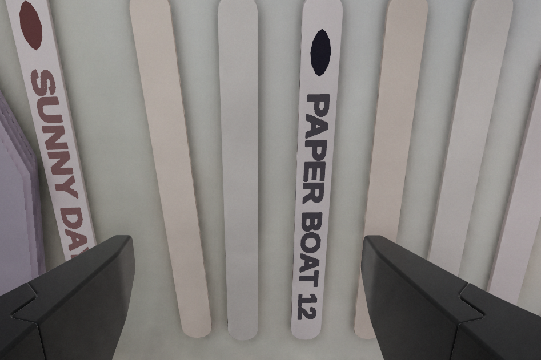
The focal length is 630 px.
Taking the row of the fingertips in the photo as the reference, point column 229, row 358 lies below it.
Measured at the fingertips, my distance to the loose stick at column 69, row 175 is 2.2 inches.
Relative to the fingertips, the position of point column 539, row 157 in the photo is higher.
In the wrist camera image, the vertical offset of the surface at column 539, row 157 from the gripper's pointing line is 0.4 inches up.
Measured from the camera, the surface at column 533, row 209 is 7.1 inches away.
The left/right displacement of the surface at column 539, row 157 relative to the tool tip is 3.1 inches right.
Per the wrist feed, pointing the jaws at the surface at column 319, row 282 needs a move down.
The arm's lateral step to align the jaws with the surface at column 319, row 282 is 0.9 inches right.
